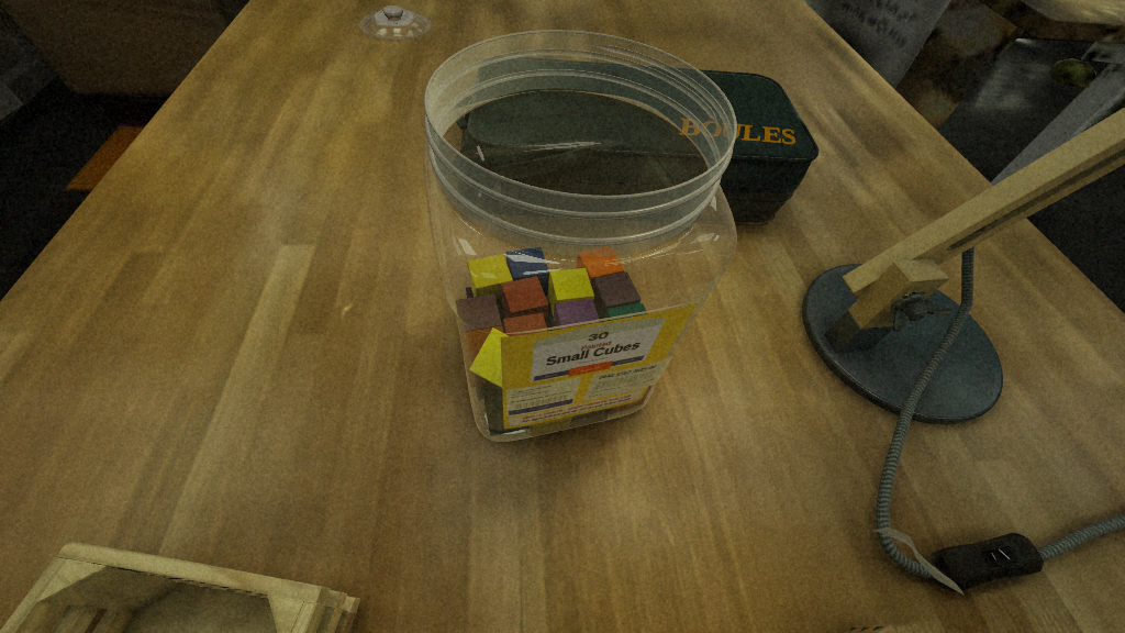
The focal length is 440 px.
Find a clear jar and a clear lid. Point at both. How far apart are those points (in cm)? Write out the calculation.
Clear jar: pixel (598, 233), depth: about 14.2 cm
Clear lid: pixel (413, 24), depth: about 59.3 cm
Gap across the image: about 42.3 cm
Depth gap = 59.3 - 14.2 = 45.1 cm
Total distance = sqrt(gap across the image^2 + depth gap^2) = sqrt(42.3^2 + 45.1^2) = 61.8 cm
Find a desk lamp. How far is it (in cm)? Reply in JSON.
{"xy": [882, 346], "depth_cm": 33.9}
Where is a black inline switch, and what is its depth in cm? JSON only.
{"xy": [983, 564], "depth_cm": 24.3}
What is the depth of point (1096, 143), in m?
0.230
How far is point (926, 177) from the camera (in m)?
0.497
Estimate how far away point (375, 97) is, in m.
0.507
